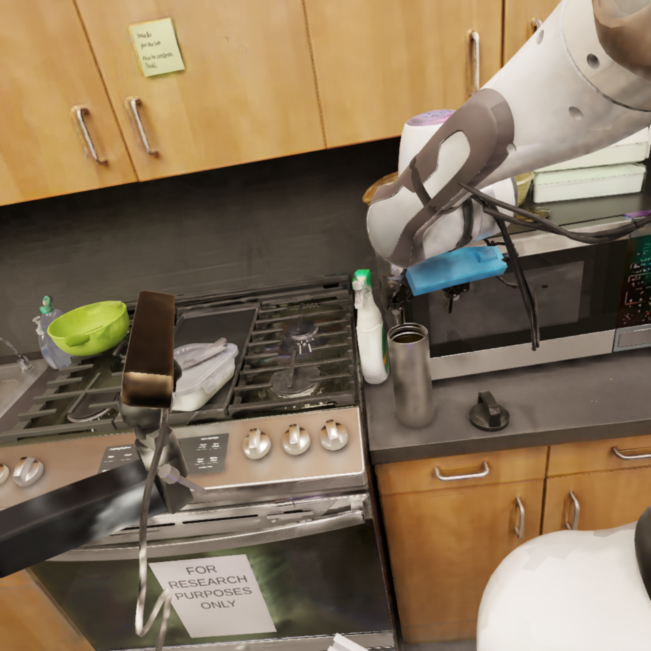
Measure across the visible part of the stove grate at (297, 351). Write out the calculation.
Real size ≈ 25.8 cm
Endpoints: (244, 358), (356, 345)
Size in pixels = √((356 − 244)² + (358 − 345)²) = 113 px
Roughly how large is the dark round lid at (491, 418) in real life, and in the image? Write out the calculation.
Real size ≈ 7.0 cm
Endpoints: (476, 403), (501, 429)
Size in pixels = √((501 − 476)² + (429 − 403)²) = 36 px
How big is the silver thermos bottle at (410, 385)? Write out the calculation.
Real size ≈ 20.8 cm
Endpoints: (406, 323), (414, 427)
Size in pixels = √((414 − 406)² + (427 − 323)²) = 104 px
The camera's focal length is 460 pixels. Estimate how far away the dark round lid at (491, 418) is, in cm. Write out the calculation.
Distance from the camera = focal length × real size ÷ size in pixels = 460 × 7.0 ÷ 36 = 89.4 cm
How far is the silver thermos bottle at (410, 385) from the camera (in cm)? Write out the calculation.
Distance from the camera = focal length × real size ÷ size in pixels = 460 × 20.8 ÷ 104 = 92.0 cm
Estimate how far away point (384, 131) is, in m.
0.91
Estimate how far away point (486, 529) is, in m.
1.04
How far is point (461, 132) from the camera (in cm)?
38.0
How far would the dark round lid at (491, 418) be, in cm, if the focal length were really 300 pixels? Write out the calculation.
Distance from the camera = focal length × real size ÷ size in pixels = 300 × 7.0 ÷ 36 = 58.3 cm
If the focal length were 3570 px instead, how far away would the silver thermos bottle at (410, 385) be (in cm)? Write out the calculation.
Distance from the camera = focal length × real size ÷ size in pixels = 3570 × 20.8 ÷ 104 = 714.0 cm
